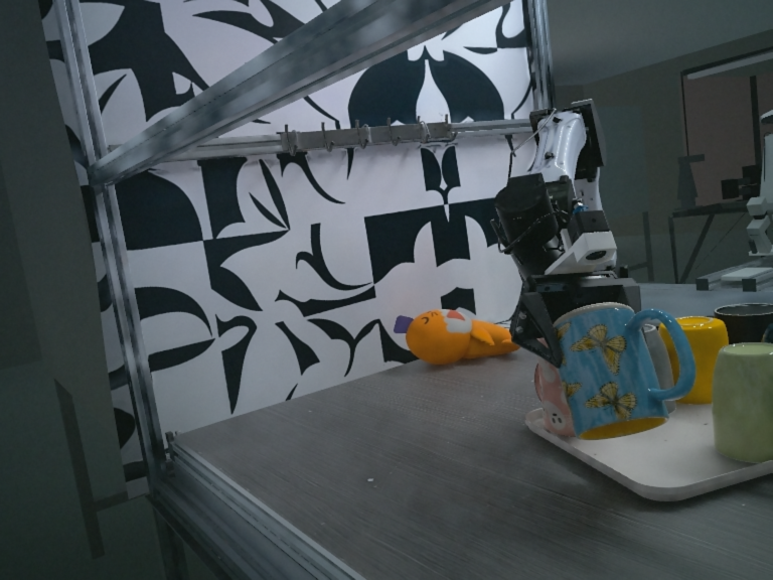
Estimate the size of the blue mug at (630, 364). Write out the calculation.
Actual size ~ 12.1 cm
Edges: (560, 382), (691, 349)
Apparent size = sqrt((691 - 560)**2 + (382 - 349)**2) = 135 px
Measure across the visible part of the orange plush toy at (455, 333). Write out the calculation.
Actual size ~ 8.9 cm
Edges: (452, 310), (460, 358)
Apparent size = sqrt((460 - 452)**2 + (358 - 310)**2) = 49 px
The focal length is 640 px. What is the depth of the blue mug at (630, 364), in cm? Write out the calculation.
Depth = focal length * actual size / apparent size = 640 * 12.1 / 135 = 57.4 cm
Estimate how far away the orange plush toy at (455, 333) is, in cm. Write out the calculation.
Depth = focal length * actual size / apparent size = 640 * 8.9 / 49 = 116.2 cm
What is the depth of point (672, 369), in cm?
80.9
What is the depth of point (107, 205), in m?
0.97
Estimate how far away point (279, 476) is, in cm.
77.2
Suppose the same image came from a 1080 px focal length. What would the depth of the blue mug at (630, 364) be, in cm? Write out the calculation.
Depth = focal length * actual size / apparent size = 1080 * 12.1 / 135 = 96.8 cm
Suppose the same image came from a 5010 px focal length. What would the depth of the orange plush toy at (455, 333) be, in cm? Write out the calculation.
Depth = focal length * actual size / apparent size = 5010 * 8.9 / 49 = 910.0 cm
